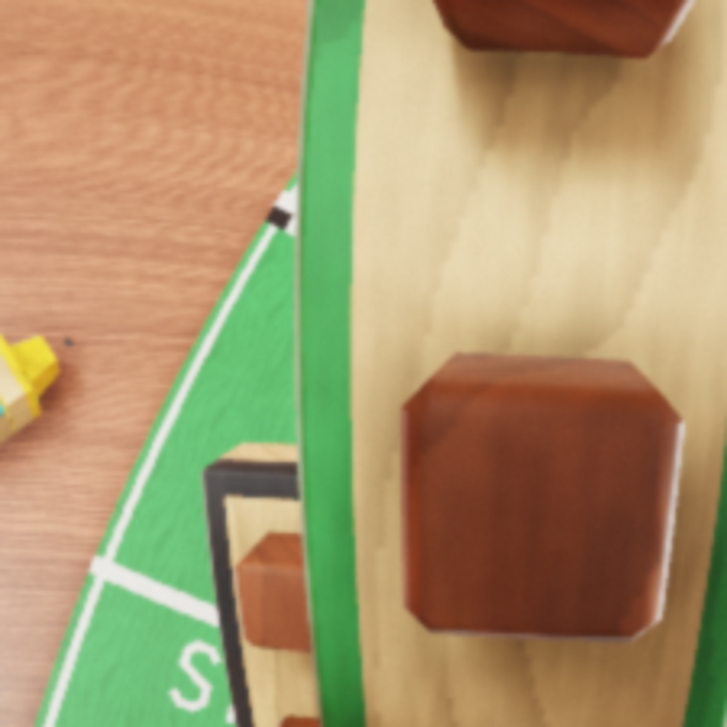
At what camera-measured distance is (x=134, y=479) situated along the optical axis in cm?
31.1

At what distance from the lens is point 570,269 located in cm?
4.1

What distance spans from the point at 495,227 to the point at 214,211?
0.365 metres

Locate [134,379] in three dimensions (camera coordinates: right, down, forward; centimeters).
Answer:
(-11.1, 0.5, 33.5)

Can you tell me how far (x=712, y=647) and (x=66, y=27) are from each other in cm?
49.2

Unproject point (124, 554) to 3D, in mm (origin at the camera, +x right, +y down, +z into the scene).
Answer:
(-107, 79, 296)

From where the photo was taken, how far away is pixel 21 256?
34.2 cm

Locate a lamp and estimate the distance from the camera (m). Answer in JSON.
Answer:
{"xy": [14, 363], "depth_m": 0.288}

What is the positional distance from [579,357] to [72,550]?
30.1 centimetres

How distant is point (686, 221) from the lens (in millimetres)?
39

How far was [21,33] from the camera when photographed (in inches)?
15.67

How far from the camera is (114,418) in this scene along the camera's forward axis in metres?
0.325

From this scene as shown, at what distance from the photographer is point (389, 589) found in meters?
0.046

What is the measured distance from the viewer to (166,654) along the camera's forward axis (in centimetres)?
28.3
